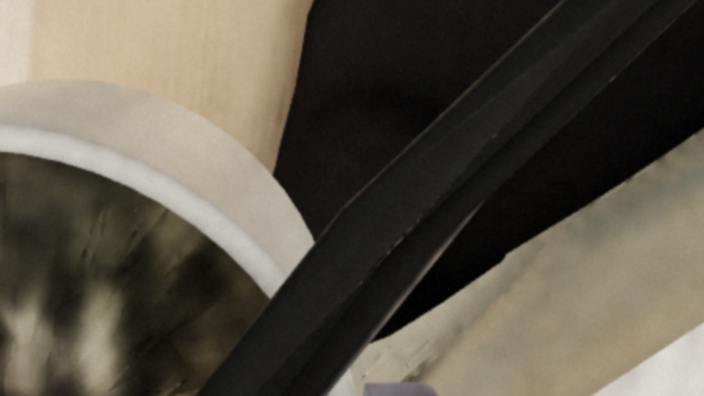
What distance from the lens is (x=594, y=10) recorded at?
0.091 m

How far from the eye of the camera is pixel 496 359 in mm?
324

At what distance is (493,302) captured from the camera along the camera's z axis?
0.373m

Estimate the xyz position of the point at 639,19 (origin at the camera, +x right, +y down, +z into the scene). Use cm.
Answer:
(1.9, -1.2, 9.8)

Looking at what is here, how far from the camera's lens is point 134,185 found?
14.2 centimetres

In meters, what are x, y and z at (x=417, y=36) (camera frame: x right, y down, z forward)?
(0.018, -0.045, 0.406)

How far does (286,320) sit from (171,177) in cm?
5.5

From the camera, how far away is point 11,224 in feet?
0.520

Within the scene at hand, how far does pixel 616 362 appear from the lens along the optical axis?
0.890ft

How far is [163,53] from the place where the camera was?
0.427 m

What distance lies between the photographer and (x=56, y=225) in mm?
160

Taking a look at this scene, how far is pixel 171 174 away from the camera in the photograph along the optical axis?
0.143 metres

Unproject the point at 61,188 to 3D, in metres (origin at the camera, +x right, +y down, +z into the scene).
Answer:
(-0.033, -0.001, 0.158)
